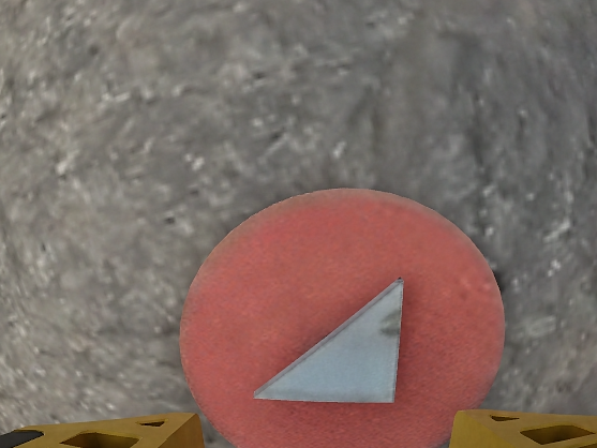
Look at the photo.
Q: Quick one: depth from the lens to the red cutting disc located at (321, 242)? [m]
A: 0.091
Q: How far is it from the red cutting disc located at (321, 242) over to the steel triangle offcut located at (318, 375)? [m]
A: 0.031
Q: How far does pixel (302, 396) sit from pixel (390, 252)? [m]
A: 0.040
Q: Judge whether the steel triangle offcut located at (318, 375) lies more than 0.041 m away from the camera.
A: Yes
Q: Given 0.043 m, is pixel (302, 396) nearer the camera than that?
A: No
